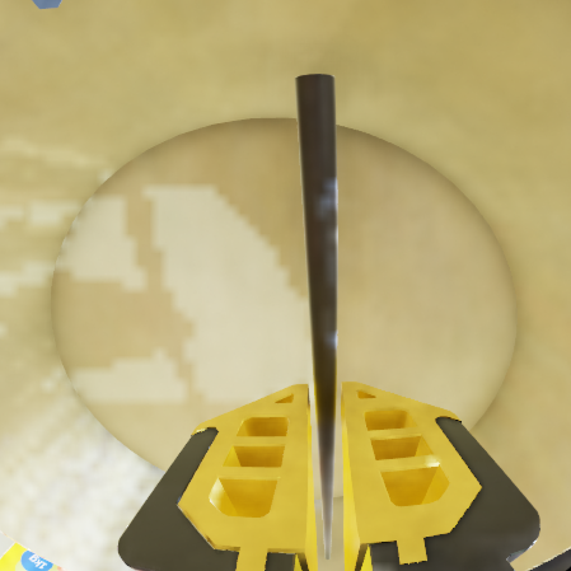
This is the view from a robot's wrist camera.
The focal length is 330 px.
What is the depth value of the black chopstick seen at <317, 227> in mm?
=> 63 millimeters
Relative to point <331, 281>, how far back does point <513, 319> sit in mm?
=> 60 millimeters
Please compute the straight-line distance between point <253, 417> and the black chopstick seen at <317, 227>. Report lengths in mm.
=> 45 millimeters
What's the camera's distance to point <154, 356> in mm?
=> 149 millimeters
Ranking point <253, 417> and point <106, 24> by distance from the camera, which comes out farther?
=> point <253, 417>
